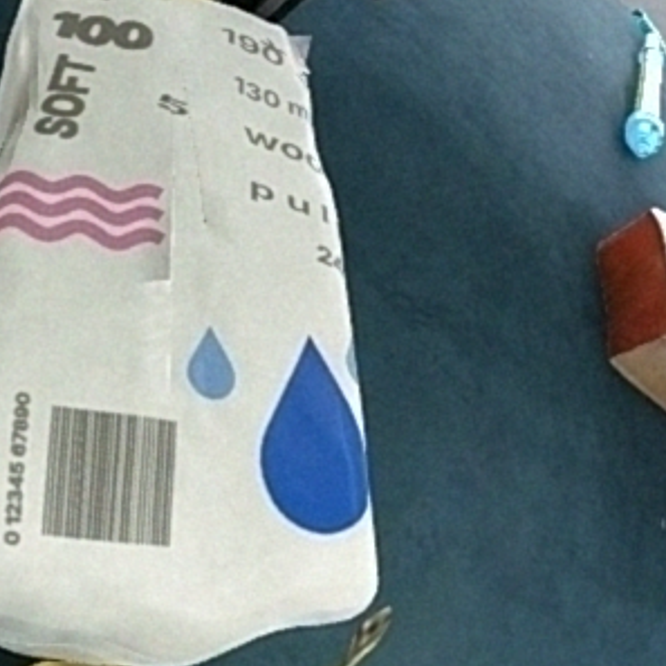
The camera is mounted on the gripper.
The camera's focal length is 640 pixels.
Compute the depth of point (x=333, y=256) in camera coordinates.
15.0 centimeters

Compute the depth of point (x=225, y=243) in camera coordinates.
13.2 centimeters

Compute the depth of point (x=61, y=252) in camera coordinates.
11.1 centimeters

Compute the depth of point (x=180, y=3) in camera coordinates.
16.3 centimeters

Compute the depth of point (x=90, y=442) in camera coordinates.
10.0 centimeters

